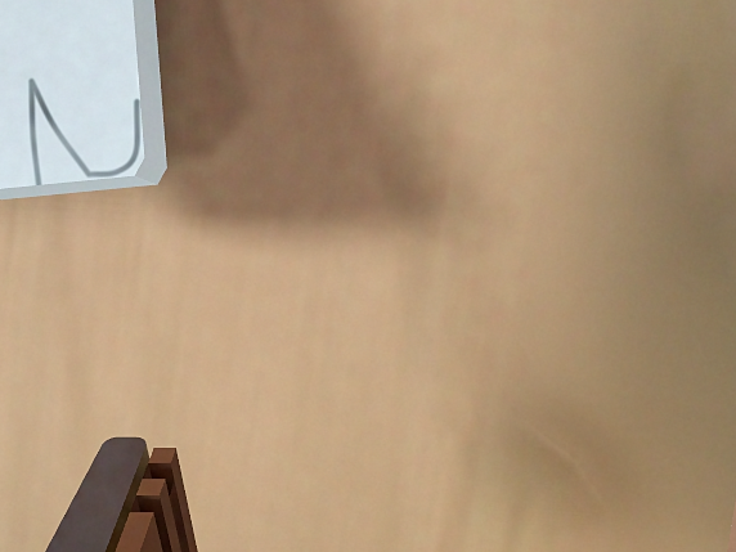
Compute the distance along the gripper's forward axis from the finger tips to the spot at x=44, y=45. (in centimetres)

11.0cm

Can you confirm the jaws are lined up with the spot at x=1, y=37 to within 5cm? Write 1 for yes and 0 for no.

0

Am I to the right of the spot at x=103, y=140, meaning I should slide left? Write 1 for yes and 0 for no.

1

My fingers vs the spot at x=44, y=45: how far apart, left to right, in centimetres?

left: 7.6cm

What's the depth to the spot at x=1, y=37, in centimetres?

19.7cm

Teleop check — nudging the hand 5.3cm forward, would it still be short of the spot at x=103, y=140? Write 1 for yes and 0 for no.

1

